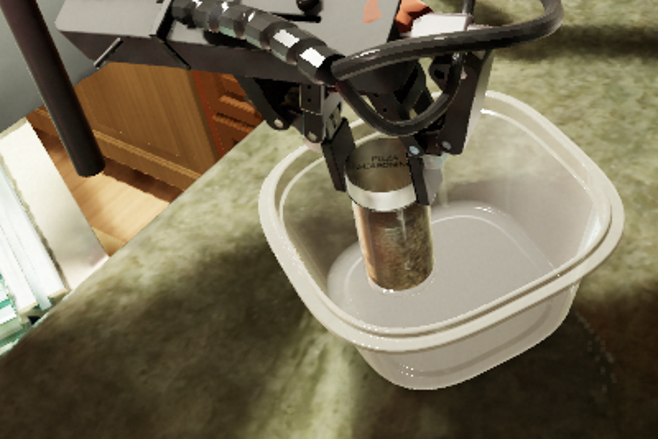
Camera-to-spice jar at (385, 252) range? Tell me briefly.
Roughly 51.7 cm from the viewpoint.
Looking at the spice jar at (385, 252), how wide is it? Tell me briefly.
I'd say 4.0 cm.
